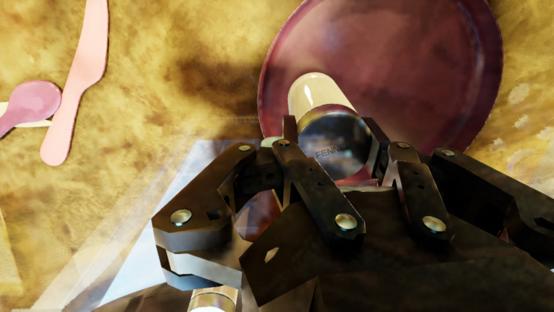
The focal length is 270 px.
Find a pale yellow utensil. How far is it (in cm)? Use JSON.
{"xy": [50, 122], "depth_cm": 24.3}
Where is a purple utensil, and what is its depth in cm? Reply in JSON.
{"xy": [41, 97], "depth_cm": 22.8}
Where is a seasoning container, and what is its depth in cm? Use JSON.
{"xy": [308, 98], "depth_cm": 16.6}
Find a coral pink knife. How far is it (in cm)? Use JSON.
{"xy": [85, 71], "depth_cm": 22.0}
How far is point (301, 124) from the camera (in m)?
0.145
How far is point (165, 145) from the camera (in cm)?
26.0
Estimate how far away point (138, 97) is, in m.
0.237
